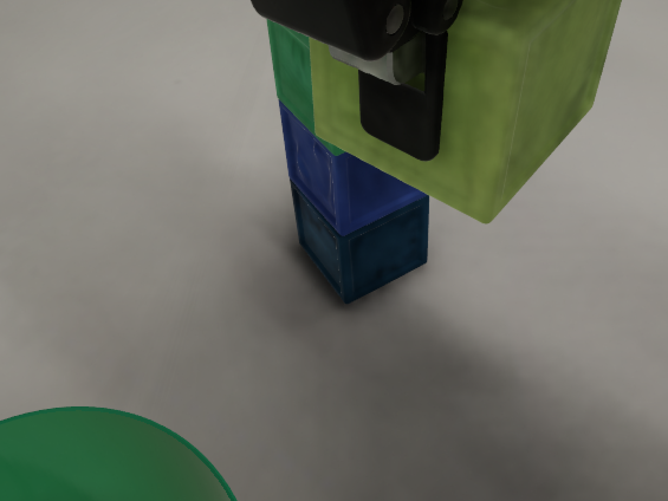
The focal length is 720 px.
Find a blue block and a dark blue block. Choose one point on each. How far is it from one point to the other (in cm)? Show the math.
Blue block: pixel (360, 196), depth ≈ 34.5 cm
Dark blue block: pixel (367, 253), depth ≈ 37.5 cm
Offset in the image plane ≈ 3.1 cm
Depth offset = 37.5 - 34.5 = 3.0 cm
Straight-line distance = √(offset in the image plane² + depth offset²) = √(3.1² + 3.0²) = 4.3 cm
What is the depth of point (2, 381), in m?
0.376
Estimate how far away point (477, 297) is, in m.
0.388
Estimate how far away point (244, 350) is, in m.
0.377
